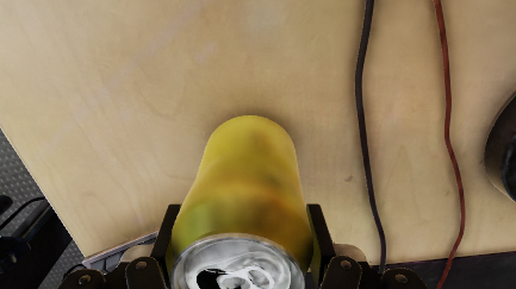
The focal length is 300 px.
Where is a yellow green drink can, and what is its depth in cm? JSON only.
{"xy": [228, 225], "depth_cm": 11.5}
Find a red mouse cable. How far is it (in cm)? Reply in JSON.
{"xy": [443, 44], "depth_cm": 19.0}
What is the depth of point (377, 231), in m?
0.27
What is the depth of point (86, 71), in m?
0.20
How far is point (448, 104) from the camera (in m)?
0.21
